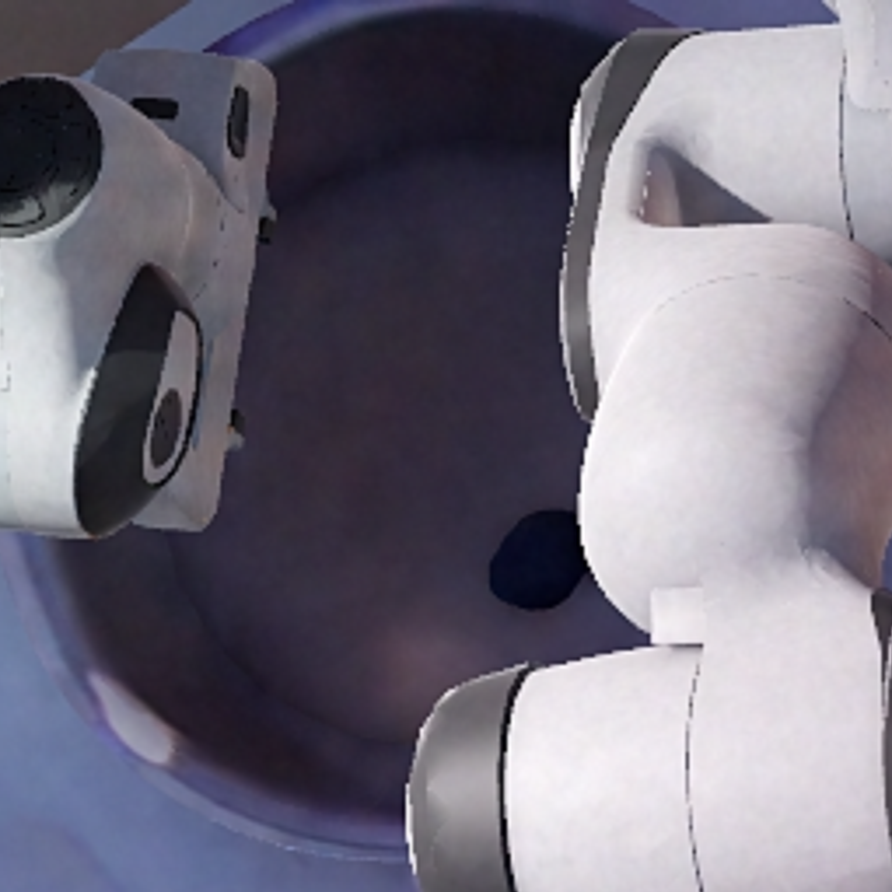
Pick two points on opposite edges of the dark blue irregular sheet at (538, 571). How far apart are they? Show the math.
Actual size ≈ 4.3 cm
Edges: (538, 510), (538, 607)
Apparent size = 607 − 510 = 97 px
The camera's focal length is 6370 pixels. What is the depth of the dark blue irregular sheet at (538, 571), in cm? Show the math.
Distance from the camera = focal length × actual size ÷ apparent size = 6370 × 4.3 ÷ 97 = 282.4 cm
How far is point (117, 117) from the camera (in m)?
2.519
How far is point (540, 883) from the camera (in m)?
2.081
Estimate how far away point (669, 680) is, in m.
2.075
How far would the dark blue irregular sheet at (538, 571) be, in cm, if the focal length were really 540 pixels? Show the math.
Distance from the camera = focal length × actual size ÷ apparent size = 540 × 4.3 ÷ 97 = 23.9 cm
